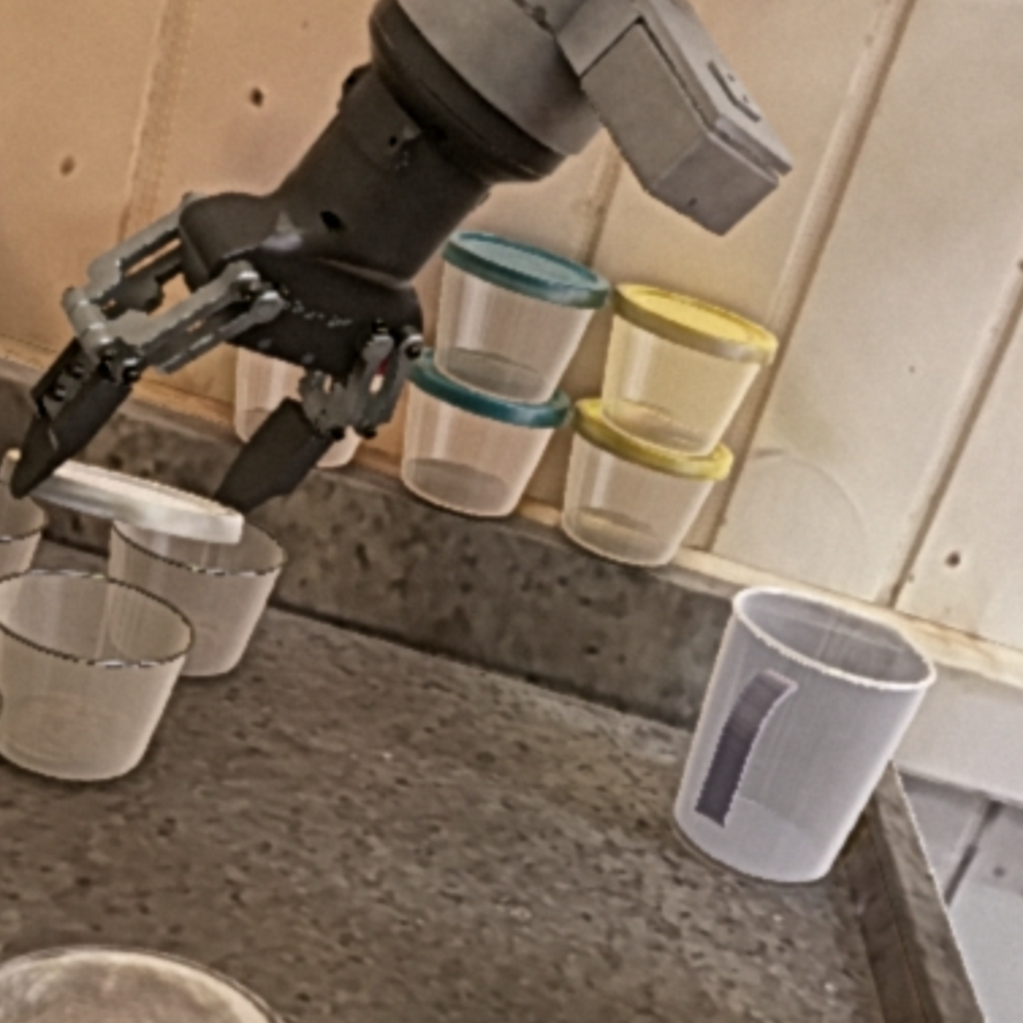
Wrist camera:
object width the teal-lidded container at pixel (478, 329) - 0.061 m
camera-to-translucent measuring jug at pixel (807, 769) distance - 0.678 m
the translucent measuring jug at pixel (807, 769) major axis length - 0.131 m
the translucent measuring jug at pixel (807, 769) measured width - 0.080 m
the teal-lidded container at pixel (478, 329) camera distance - 0.741 m
